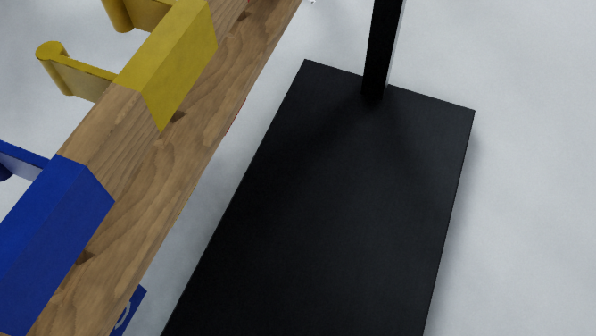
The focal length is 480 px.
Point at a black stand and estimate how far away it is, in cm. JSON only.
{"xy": [292, 289], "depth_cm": 26.6}
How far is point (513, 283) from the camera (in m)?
0.28
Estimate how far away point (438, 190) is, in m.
0.30
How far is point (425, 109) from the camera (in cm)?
33.5
